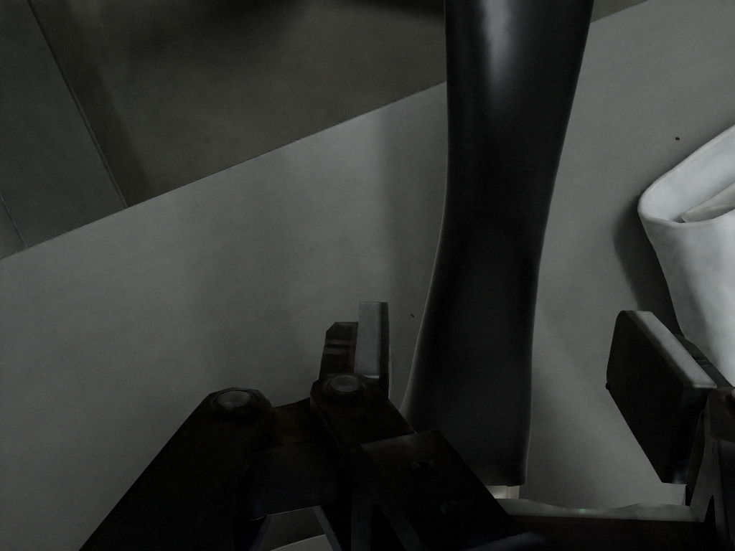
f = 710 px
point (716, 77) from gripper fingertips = 5.3 in
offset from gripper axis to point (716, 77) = right: 3.4 in, up: 2.0 in
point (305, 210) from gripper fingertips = 3.3 in
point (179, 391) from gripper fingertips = 4.5 in
